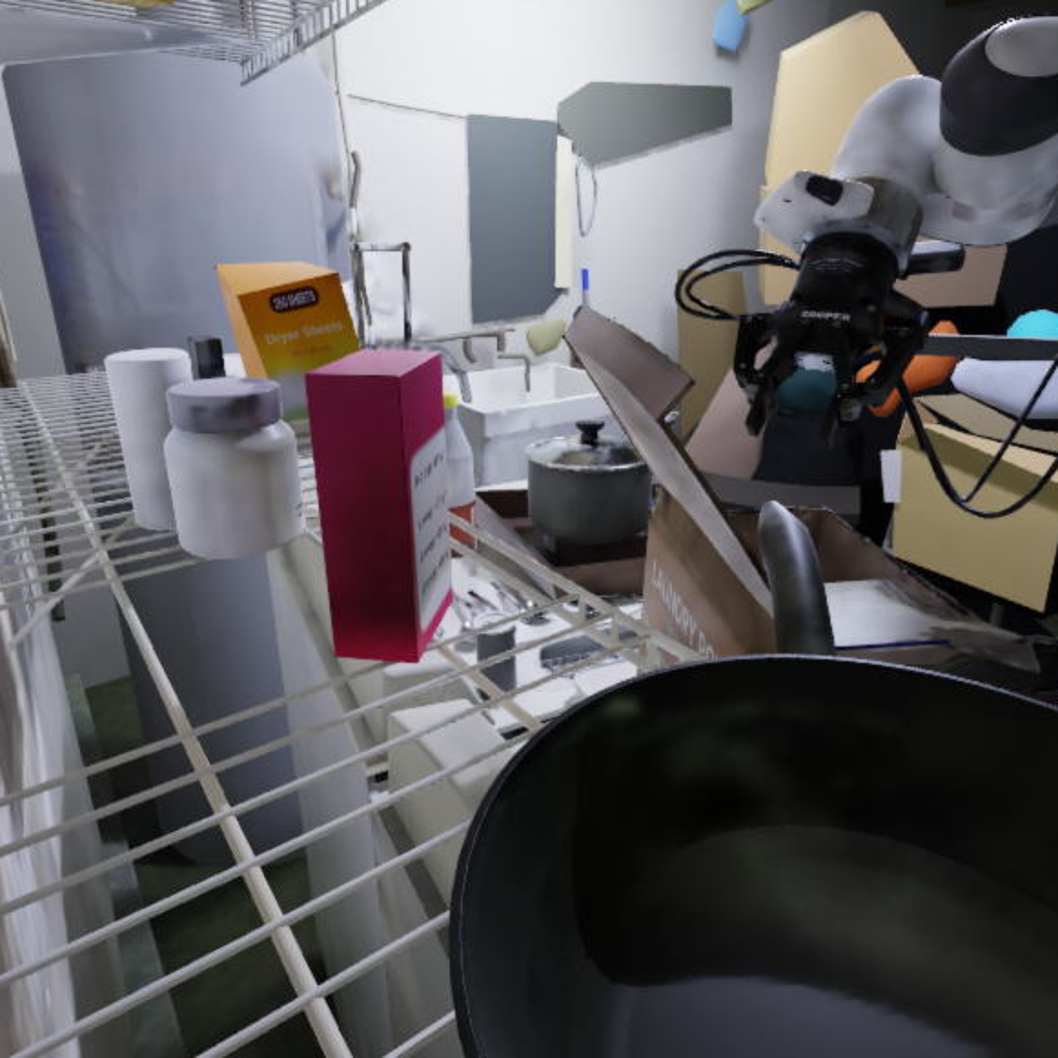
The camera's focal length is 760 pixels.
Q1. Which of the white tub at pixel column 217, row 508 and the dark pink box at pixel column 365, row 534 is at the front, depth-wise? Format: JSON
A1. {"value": "dark pink box"}

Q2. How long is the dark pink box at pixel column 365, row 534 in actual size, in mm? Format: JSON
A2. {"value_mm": 140}

